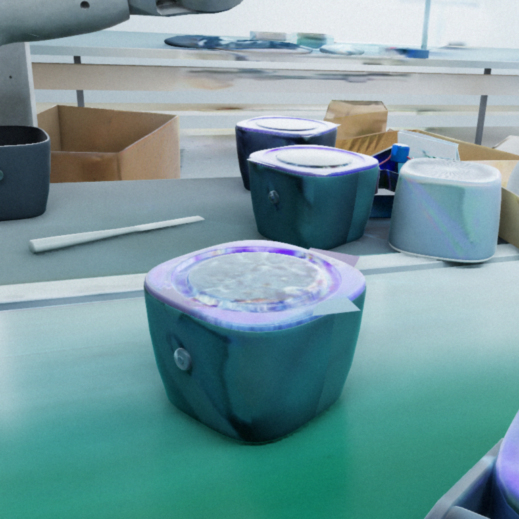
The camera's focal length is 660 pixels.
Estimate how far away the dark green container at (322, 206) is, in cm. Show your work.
True size: about 15.2 cm
Opposite edges: (252, 204), (371, 208)
Size in pixels = sqrt((371 - 252)^2 + (208 - 204)^2) = 119 px
Depth = focal length * true size / size in pixels = 660 * 15.2 / 119 = 84.3 cm
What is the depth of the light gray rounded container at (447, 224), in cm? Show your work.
True size: about 13.2 cm
Opposite edges: (393, 202), (499, 214)
Size in pixels = sqrt((499 - 393)^2 + (214 - 202)^2) = 107 px
Depth = focal length * true size / size in pixels = 660 * 13.2 / 107 = 81.4 cm
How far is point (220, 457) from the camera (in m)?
0.460
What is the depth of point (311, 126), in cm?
104.4
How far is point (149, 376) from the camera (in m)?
0.550
